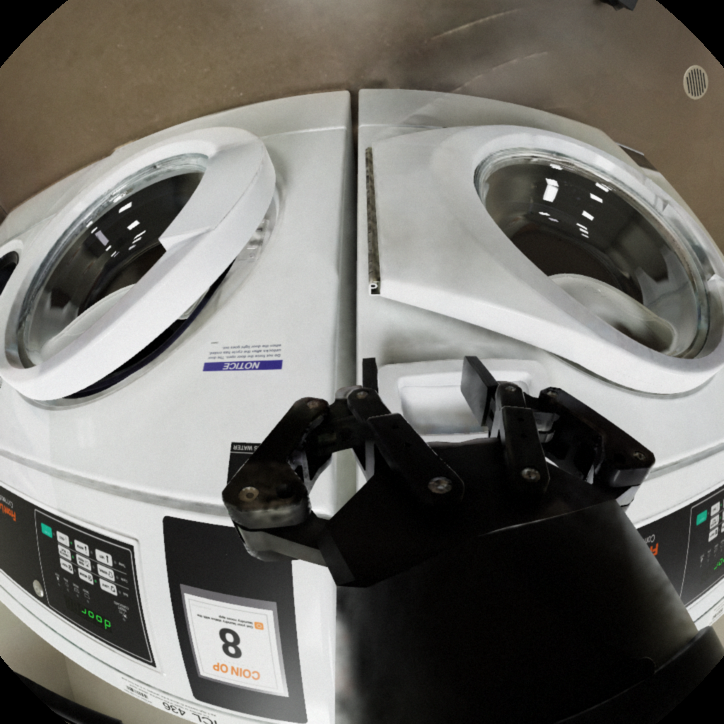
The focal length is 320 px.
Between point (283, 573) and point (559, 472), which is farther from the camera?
point (283, 573)

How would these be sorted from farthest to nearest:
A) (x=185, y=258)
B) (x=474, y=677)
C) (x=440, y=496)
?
(x=185, y=258) > (x=440, y=496) > (x=474, y=677)

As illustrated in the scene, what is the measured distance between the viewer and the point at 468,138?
0.358 m

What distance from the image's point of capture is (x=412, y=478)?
0.076 meters

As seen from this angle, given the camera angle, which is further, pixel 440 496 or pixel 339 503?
pixel 339 503

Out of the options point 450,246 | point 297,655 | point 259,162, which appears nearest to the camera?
point 297,655

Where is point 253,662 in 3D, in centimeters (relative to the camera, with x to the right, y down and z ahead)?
(-8.5, 23.6, 16.3)

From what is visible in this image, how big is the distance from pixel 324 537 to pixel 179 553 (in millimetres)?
209

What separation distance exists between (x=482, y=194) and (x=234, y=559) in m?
0.464

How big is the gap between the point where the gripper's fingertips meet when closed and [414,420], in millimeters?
59

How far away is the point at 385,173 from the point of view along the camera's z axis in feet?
1.058

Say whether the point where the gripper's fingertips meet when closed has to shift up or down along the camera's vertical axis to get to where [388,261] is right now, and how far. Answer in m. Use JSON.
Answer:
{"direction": "up", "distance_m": 0.090}

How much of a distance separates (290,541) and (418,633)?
48mm

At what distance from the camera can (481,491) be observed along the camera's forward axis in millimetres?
77

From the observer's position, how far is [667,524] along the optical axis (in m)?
0.176

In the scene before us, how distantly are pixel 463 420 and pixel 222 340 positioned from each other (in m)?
0.210

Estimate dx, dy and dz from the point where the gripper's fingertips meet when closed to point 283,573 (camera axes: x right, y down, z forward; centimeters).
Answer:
(-8.5, 14.3, 1.6)

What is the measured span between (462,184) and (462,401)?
24.2cm

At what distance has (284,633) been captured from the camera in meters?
0.173

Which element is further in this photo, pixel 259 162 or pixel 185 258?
pixel 259 162

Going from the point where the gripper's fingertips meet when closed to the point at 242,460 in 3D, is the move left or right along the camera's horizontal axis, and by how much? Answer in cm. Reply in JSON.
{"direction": "left", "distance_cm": 11.9}

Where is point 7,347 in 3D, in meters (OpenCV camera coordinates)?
(-0.488, -0.020, 0.246)

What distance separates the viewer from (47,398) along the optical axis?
0.228 m

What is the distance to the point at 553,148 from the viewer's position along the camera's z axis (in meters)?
0.401

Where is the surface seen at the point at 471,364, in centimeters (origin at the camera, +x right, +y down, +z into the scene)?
(5.4, 0.1, 15.4)

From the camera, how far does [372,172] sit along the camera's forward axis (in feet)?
1.109

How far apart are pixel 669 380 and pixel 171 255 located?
0.473m
